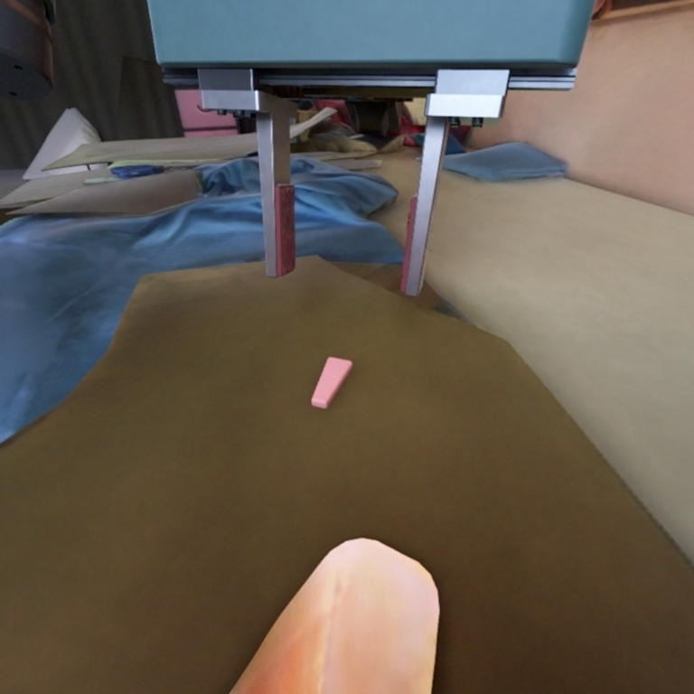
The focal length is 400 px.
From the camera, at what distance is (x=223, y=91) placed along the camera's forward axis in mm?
150

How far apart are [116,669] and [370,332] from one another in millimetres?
180

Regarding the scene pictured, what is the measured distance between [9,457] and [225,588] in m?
0.113

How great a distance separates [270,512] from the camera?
148mm

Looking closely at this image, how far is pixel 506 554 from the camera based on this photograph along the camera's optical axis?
13.8cm

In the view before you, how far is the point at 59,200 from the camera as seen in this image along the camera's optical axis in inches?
21.82

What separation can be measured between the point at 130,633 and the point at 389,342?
6.65 inches

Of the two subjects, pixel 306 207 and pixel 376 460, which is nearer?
pixel 376 460

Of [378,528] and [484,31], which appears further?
[378,528]

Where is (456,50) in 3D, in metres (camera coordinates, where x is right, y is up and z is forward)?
(0.034, 0.092, 0.123)

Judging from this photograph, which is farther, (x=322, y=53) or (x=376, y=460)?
(x=376, y=460)

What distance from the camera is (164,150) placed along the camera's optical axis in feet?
3.358

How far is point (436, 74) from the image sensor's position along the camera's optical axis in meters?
0.129

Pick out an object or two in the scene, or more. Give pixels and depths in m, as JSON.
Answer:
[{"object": "folded blue cloth", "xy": [523, 162], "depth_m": 0.751}]

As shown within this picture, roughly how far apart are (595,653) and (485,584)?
33 millimetres

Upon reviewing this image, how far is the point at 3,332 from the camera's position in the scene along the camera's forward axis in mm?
278

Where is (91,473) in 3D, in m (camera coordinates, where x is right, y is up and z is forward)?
(-0.103, -0.051, 0.160)

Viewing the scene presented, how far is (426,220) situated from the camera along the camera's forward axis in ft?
0.518
